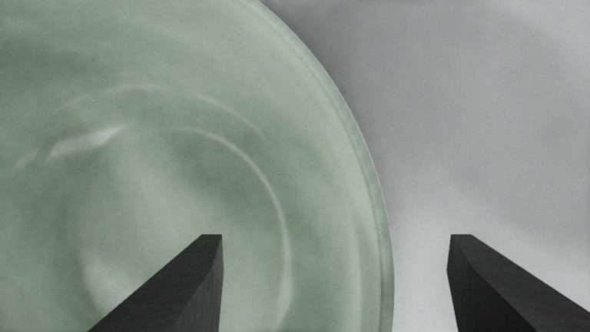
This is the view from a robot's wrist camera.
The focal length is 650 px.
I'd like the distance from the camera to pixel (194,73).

6.7 inches.

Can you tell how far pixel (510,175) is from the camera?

6.4 inches.

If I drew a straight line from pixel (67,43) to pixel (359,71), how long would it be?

3.0 inches.

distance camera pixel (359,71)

6.8 inches.

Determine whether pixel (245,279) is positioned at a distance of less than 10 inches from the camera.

Yes.

